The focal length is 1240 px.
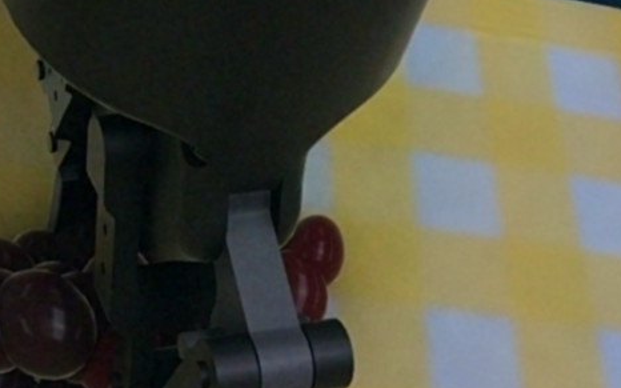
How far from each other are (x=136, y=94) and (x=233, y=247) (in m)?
0.035

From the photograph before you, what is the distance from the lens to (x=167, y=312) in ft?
0.801

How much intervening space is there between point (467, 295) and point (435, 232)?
0.022 m

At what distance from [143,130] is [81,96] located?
34 millimetres

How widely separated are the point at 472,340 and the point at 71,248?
12.2 cm

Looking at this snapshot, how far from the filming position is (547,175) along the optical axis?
1.315 ft

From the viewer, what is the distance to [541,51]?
1.417 feet

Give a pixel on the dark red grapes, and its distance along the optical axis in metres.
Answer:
[48,327], 0.254 metres

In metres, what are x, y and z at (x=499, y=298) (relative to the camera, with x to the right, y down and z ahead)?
(0.055, 0.030, 0.369)

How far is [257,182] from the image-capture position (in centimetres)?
20.7

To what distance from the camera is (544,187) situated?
39.8cm

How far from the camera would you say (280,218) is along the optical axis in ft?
0.693

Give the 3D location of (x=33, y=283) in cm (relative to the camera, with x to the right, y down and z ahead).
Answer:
(-5.8, 1.9, 25.8)

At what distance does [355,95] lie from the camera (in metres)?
0.201

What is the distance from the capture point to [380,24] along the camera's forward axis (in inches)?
7.40
